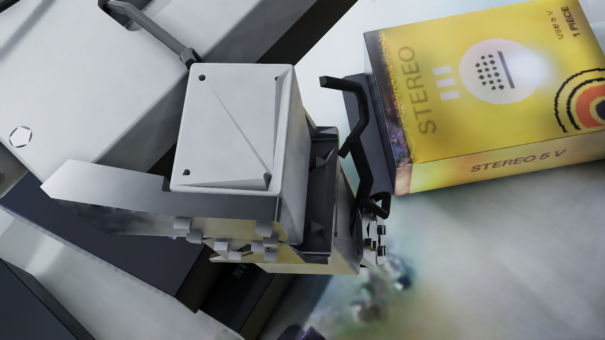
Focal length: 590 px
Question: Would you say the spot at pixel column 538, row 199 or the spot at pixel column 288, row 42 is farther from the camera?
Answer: the spot at pixel column 538, row 199

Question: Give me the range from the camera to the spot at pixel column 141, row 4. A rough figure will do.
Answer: 17 cm

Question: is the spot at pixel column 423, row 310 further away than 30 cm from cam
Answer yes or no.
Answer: yes

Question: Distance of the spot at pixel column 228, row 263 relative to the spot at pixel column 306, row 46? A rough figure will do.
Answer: 28 cm

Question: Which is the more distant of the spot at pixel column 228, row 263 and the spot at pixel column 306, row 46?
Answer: the spot at pixel column 228, row 263

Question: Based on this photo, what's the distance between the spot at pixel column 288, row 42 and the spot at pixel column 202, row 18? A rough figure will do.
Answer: 3 cm

